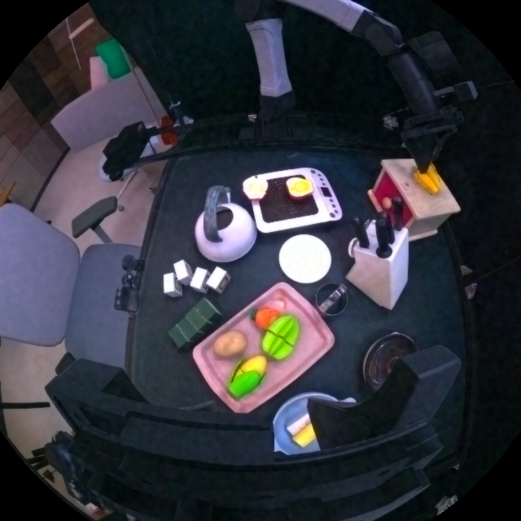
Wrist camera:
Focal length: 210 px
[INFO] shift to point the gripper at the white kettle at pixel (x=220, y=228): Left by 7.8 cm; up by 10.5 cm
[INFO] the halved toy food at pixel (x=253, y=191) lateral displacement from the jaws: Left by 0.7 cm
[INFO] the white kettle at pixel (x=220, y=228) forward offset from the jaw tips along the approach axis: 34.6 cm
[INFO] closest to fingertips between the toy egg at pixel (x=227, y=341) and the white round dish at pixel (x=307, y=268): The toy egg
[INFO] the white block at pixel (x=216, y=278) offset from gripper (L/R): Left by 7.1 cm
[INFO] forward end effector travel left to the halved toy food at pixel (x=253, y=191): 32.1 cm
